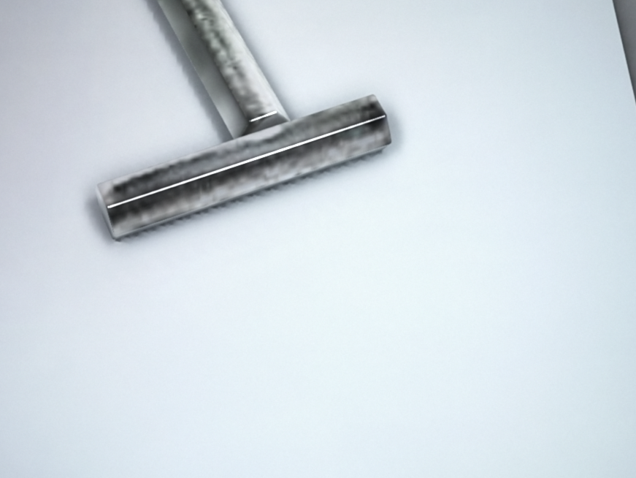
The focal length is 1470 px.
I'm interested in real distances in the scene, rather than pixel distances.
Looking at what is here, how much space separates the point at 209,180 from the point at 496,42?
0.078m

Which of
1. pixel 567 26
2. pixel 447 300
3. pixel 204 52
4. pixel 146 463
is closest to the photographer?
pixel 146 463

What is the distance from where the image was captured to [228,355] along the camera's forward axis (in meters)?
0.278

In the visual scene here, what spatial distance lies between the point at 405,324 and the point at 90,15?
4.15 inches

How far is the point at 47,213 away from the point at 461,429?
9.4 cm

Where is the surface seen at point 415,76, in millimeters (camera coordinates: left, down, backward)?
(-21, -35, -321)

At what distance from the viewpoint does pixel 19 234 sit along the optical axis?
0.294 m

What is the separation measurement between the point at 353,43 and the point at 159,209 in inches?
2.59

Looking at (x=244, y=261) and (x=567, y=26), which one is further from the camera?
(x=567, y=26)

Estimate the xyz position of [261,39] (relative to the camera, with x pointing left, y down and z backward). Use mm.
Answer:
(12, -44, -326)

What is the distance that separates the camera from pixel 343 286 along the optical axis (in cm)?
28.8

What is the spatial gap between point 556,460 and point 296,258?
0.065 meters

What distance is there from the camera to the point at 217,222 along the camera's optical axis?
296 millimetres

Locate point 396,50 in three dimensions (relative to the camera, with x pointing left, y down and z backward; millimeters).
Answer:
(-17, -42, -325)

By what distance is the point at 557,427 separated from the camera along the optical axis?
0.888 ft

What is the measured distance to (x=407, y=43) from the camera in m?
0.326

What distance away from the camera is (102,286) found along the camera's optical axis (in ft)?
0.941

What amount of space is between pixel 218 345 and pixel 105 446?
29 mm

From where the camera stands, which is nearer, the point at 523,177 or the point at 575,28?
the point at 523,177

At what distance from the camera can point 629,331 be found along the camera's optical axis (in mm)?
283

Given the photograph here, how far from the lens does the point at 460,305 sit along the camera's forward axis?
0.286m

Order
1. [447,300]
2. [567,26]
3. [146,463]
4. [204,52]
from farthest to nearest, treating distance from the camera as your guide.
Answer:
[567,26] > [204,52] > [447,300] > [146,463]

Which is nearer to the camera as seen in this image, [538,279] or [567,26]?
[538,279]
